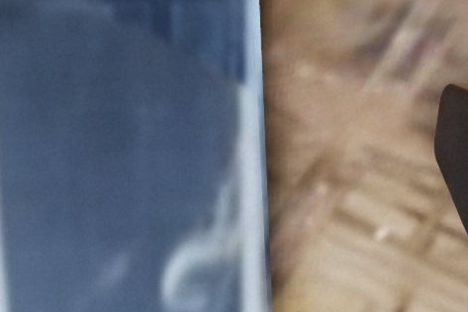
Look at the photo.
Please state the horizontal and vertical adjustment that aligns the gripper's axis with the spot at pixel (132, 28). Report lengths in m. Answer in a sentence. Aligning the claw with the spot at pixel (132, 28) in the gripper's frame takes 0.002 m to the right and 0.011 m up.
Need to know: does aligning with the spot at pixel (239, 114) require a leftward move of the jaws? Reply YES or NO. NO
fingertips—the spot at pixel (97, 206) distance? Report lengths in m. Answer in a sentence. The distance separating the spot at pixel (97, 206) from the fingertips is 0.018 m.
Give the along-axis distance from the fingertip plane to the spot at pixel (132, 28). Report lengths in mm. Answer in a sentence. To be level with the spot at pixel (132, 28), the gripper must still advance 10 mm.
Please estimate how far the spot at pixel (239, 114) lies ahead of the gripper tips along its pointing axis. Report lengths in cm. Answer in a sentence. The fingertips would draw level with the spot at pixel (239, 114) after a forward move of 1.0 cm.
